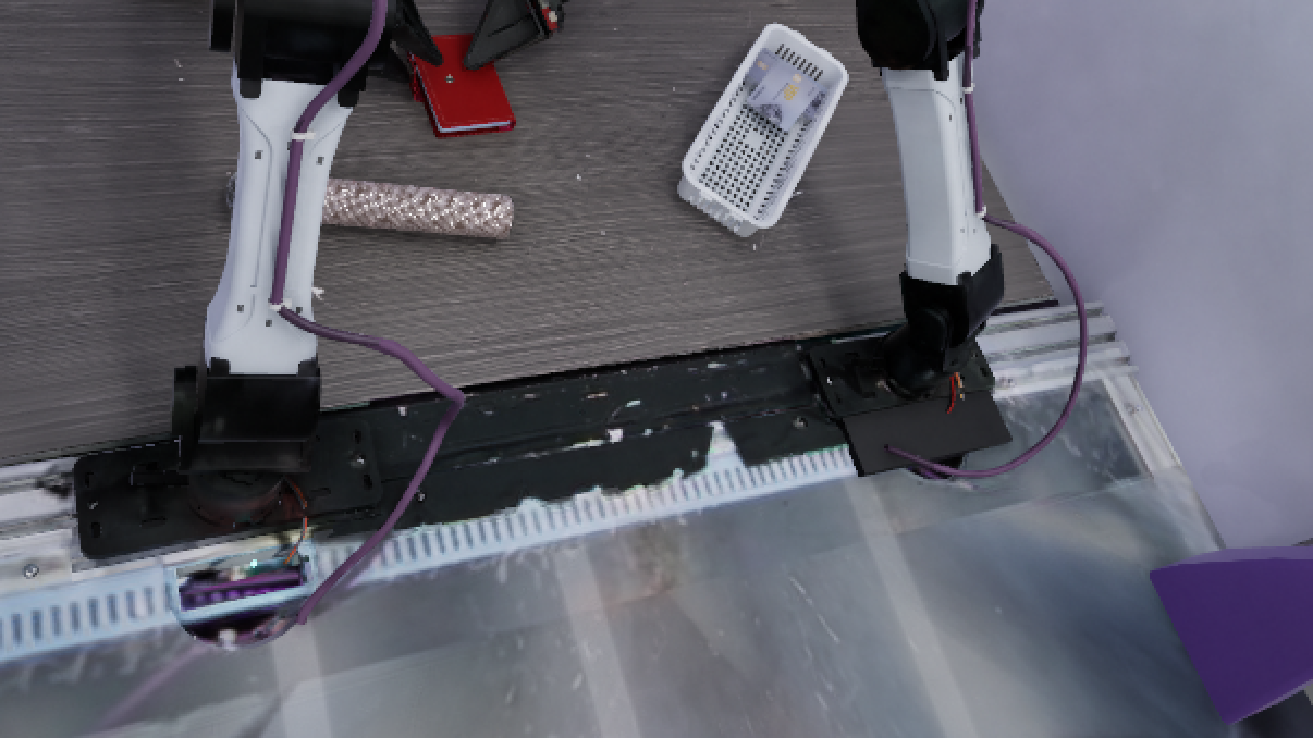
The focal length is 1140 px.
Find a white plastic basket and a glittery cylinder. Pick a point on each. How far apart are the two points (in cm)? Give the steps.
White plastic basket: pixel (708, 205), depth ≈ 109.7 cm
Glittery cylinder: pixel (423, 203), depth ≈ 95.3 cm
Difference in the image plane ≈ 24.8 cm
Depth difference = 109.7 - 95.3 = 14.4 cm
Distance = √(difference in the image plane² + depth difference²) = √(24.8² + 14.4²) = 28.7 cm
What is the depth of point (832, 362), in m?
1.05
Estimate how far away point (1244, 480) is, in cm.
112.9
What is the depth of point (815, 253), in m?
1.14
